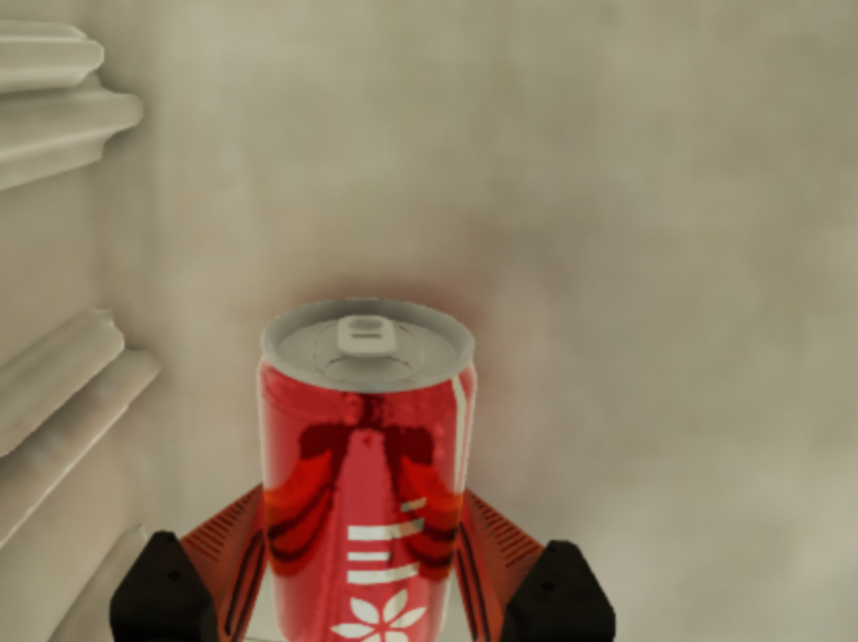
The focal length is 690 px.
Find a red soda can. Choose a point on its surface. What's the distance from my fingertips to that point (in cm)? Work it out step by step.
Where the fingertips would meet: pixel (362, 529), depth ≈ 20.1 cm
Red soda can: pixel (331, 433), depth ≈ 15.2 cm
Ahead = object depth − fingertip depth = 15.2 − 20.1 = -4.9 cm
Right of the fingertips ≈ -0.7 cm
Down from the fingertips ≈ -3.0 cm
Total distance = √(ahead² + right² + down²) = √((-4.9)² + (-0.7)² + (-3.0)²) = 5.8 cm
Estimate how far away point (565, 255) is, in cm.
19.8
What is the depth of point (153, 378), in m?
0.235
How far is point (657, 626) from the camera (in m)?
0.256
